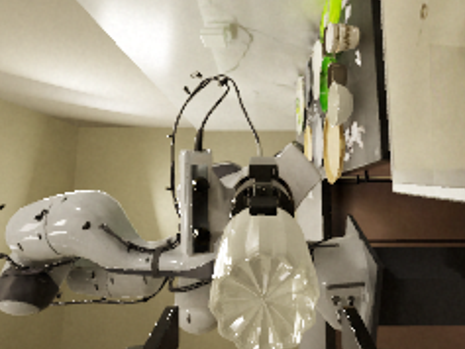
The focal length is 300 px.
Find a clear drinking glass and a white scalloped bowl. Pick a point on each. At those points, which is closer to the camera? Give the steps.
Clear drinking glass: at (267, 248), depth ≈ 17.8 cm
White scalloped bowl: at (344, 104), depth ≈ 72.7 cm
Comparison: 17.8 < 72.7
Closer: clear drinking glass
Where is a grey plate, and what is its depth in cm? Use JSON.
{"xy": [316, 132], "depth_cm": 123.0}
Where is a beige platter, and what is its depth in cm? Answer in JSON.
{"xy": [328, 142], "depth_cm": 101.5}
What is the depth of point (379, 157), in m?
0.584
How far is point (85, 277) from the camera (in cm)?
62.3
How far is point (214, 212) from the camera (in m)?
0.390
